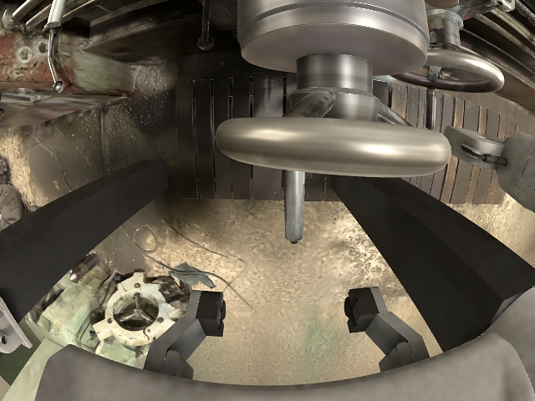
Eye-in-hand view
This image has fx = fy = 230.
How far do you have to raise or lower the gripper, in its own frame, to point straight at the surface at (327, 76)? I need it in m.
up by 0.096 m
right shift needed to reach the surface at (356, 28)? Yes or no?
yes
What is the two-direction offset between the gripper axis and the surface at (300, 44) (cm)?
right by 0.4 cm and up by 10.9 cm
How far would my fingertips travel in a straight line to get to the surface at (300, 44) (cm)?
11.5 cm
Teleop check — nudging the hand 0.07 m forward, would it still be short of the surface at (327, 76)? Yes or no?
no
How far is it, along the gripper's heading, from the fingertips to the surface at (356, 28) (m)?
0.015 m
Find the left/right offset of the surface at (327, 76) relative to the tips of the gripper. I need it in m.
right by 0.017 m
